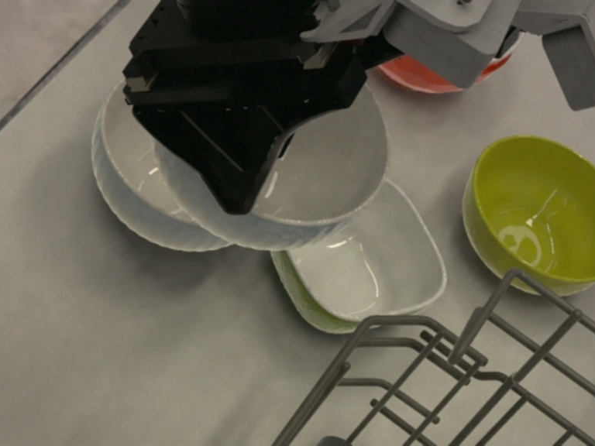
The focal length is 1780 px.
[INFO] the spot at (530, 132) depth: 1.244 meters
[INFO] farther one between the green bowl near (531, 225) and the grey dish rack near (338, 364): the green bowl
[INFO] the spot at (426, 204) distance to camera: 1.167 meters
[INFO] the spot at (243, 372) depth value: 1.035 meters
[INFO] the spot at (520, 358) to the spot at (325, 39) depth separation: 0.458 meters
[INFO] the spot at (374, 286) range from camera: 1.102 meters
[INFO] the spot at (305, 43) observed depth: 0.669 meters
